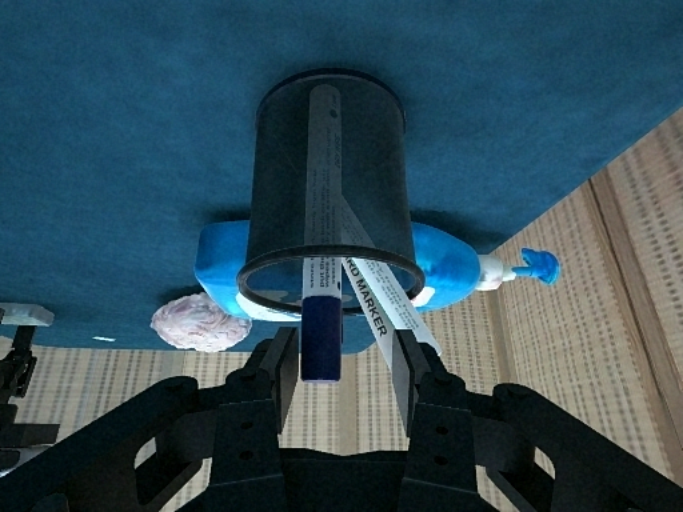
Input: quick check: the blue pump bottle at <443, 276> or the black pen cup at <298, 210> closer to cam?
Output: The black pen cup.
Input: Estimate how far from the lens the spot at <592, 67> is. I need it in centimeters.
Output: 18.8 centimeters.
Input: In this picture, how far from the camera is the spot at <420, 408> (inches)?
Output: 3.4 inches.
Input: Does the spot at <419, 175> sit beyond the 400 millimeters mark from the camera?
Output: Nope.
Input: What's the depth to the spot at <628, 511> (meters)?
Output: 0.067 meters.
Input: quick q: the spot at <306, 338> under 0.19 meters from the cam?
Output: Yep.
